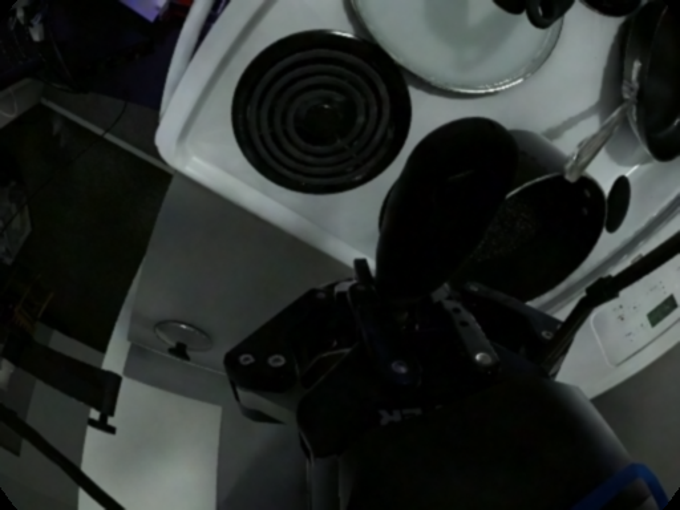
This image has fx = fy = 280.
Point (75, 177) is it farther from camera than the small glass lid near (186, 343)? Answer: yes
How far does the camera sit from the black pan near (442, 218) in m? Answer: 0.070 m
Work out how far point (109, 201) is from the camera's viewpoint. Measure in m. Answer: 1.294 m
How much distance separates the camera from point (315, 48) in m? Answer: 0.221 m
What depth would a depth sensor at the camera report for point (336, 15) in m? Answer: 0.191 m
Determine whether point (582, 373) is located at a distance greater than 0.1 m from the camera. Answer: yes
